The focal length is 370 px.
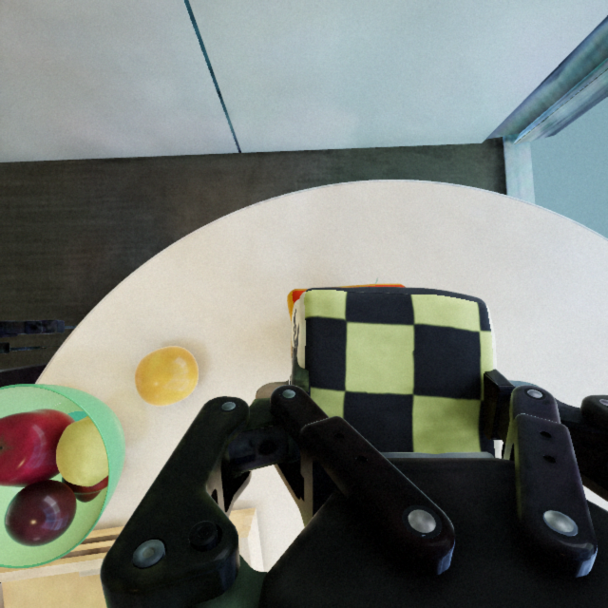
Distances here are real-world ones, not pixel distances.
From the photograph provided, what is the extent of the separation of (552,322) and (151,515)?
450 mm

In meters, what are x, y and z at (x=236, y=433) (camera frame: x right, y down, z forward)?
(-0.019, 0.037, 0.104)

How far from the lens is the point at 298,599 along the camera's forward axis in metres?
0.060

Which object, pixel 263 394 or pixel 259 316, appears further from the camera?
pixel 259 316

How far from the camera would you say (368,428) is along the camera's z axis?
134 mm

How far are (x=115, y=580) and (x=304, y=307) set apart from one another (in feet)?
0.315

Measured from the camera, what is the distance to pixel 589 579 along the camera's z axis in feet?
0.207

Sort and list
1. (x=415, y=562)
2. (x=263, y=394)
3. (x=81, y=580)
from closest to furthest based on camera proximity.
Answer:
(x=415, y=562)
(x=263, y=394)
(x=81, y=580)

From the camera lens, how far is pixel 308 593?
6.1cm

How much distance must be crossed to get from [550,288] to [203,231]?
0.390 meters

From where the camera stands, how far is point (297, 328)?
0.150 metres

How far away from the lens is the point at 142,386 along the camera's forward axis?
1.121 ft

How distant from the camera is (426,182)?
409mm

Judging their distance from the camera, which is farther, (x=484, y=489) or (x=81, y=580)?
(x=81, y=580)

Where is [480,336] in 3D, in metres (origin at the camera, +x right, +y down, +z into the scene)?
(0.066, 0.012, 0.136)

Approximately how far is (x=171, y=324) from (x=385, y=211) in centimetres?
26.7

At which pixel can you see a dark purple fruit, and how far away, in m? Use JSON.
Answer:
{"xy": [49, 510], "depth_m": 0.313}

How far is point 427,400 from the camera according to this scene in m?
0.135

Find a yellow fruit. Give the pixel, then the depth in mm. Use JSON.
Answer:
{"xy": [162, 370], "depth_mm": 343}
